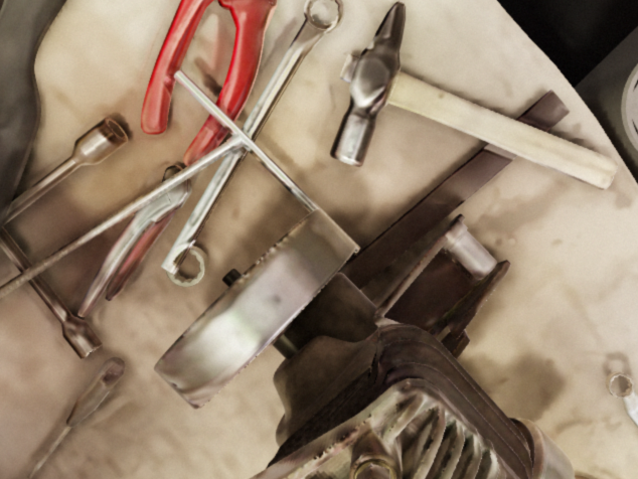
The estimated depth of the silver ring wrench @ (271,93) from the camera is 378 mm.
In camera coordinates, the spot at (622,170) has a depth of 375 mm.
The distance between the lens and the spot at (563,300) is 385 mm.
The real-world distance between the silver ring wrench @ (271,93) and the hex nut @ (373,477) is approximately 262 mm.
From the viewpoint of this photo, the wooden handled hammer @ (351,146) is 367 mm away.
